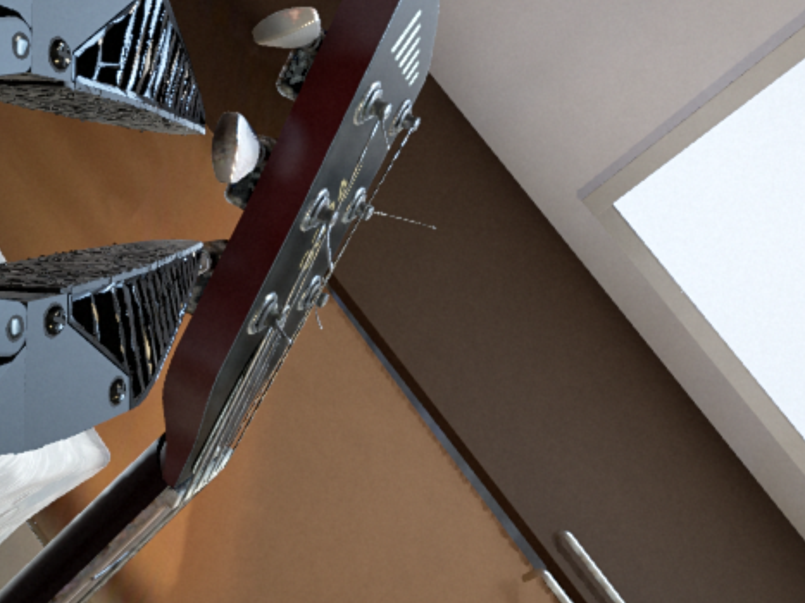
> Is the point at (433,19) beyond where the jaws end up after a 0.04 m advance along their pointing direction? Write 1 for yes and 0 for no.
1
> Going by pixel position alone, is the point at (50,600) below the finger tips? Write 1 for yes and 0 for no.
1.
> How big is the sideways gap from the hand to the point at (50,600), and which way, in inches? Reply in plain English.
Centering the tool tip on the point at (50,600) calls for a sideways translation of 2.6 in left.
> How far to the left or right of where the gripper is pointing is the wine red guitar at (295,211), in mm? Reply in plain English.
To line the gripper up with the wine red guitar at (295,211), it needs to move 18 mm right.
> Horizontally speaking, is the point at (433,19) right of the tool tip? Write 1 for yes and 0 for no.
1
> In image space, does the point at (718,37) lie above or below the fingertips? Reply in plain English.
The point at (718,37) appears above the fingertips in the frame.
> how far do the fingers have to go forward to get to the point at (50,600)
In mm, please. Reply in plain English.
Counting only the direction the gripper points, the point at (50,600) is ahead of the jaw tips by 44 mm.
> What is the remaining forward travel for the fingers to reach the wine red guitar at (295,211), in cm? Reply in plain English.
Projected onto the approach axis, the distance from the fingertips to the wine red guitar at (295,211) comes to 3.1 cm.
